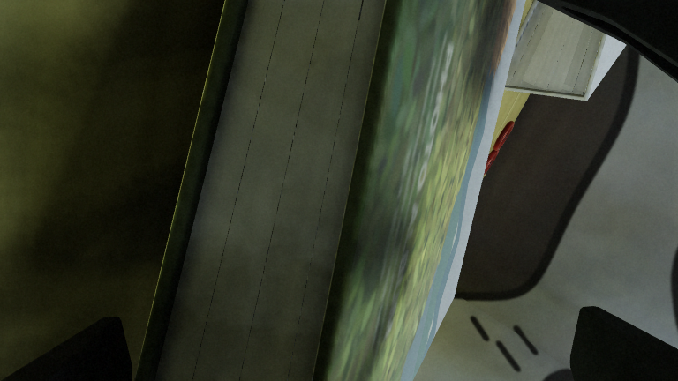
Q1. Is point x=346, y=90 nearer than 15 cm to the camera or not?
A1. yes

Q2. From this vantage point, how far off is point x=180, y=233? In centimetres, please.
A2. About 8.5 cm from the camera.

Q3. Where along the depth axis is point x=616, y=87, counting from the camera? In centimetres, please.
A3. The camera is 51.2 cm from point x=616, y=87.

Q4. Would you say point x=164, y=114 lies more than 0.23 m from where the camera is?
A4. no

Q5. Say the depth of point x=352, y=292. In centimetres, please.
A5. Depth: 8.1 cm.

